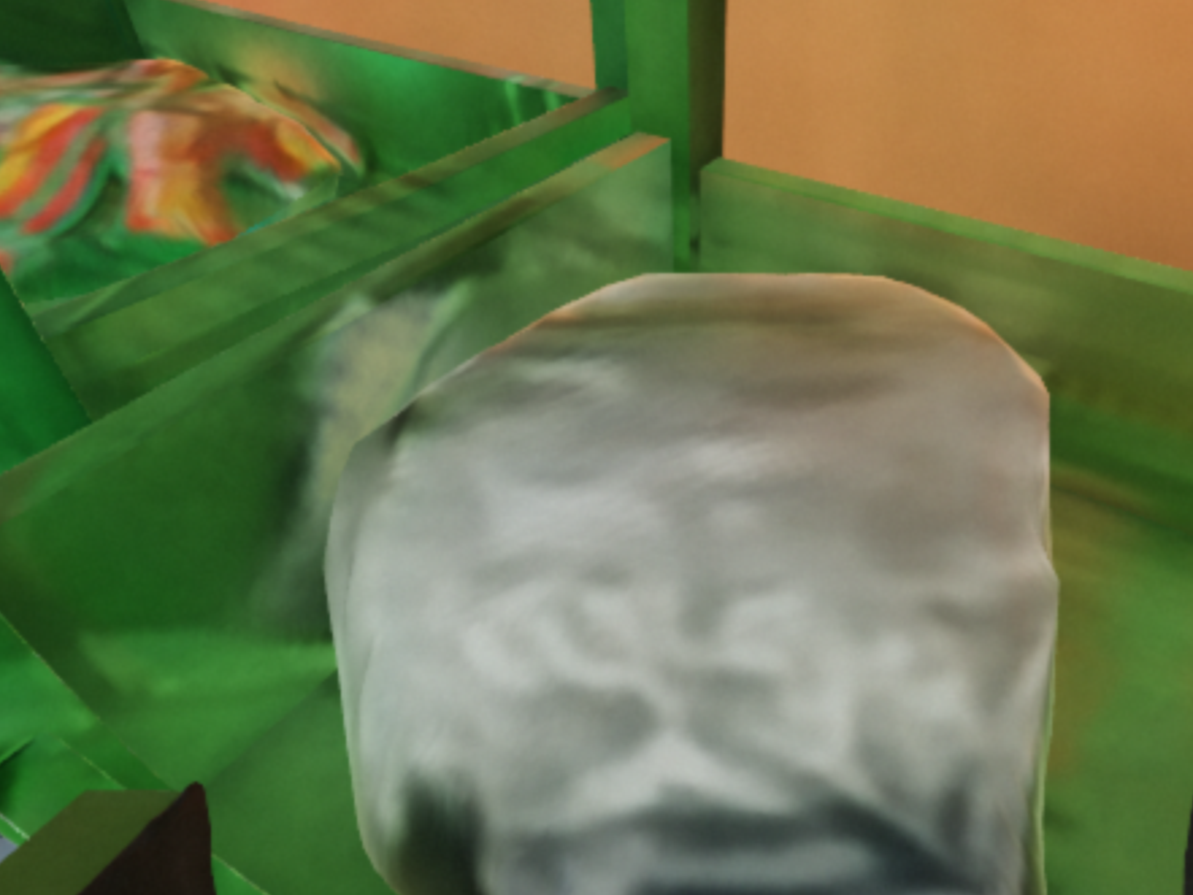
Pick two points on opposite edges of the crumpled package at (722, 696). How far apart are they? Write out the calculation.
Actual size ≈ 8.6 cm
Opposite edges: (340, 699), (1054, 695)
Apparent size = √((1054 - 340)² + (699 - 695)²) = 714 px
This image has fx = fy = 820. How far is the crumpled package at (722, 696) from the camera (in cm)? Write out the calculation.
Distance from the camera = focal length · actual size / apparent size = 820 · 8.6 / 714 = 9.9 cm
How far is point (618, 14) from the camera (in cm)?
21.2
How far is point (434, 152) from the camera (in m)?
0.289
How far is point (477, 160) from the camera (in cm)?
18.7
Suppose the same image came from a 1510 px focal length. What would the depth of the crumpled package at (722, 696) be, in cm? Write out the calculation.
Distance from the camera = focal length · actual size / apparent size = 1510 · 8.6 / 714 = 18.2 cm
